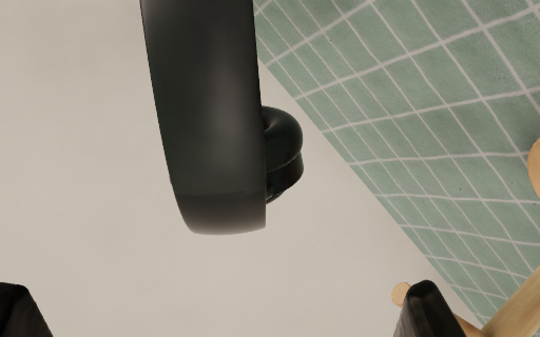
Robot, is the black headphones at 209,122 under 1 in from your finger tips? No
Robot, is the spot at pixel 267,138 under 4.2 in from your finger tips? No
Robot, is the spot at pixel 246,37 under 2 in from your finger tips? No
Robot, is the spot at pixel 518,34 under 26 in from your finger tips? Yes
